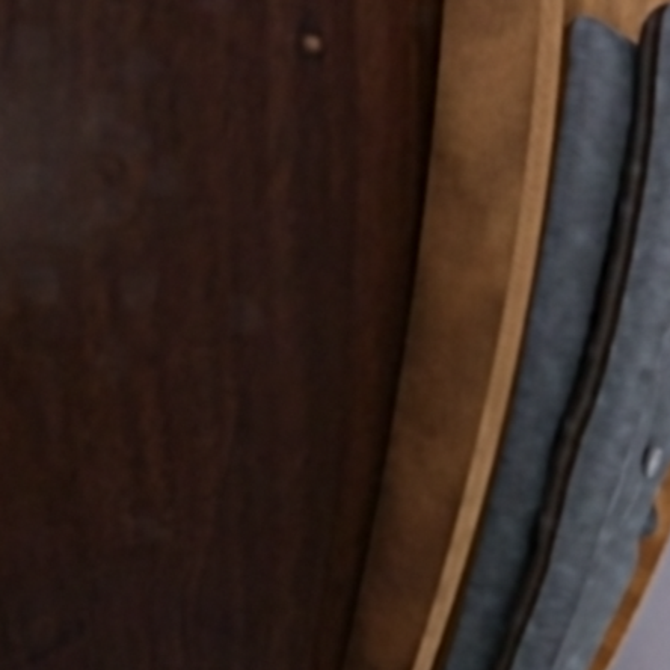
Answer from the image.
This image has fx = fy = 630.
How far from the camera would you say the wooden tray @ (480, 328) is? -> 12.9 cm.
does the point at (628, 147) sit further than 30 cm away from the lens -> No.
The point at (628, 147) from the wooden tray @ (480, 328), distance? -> 5.8 cm.
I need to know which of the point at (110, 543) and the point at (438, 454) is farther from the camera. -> The point at (438, 454).
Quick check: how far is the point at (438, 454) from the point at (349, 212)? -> 5.7 cm.
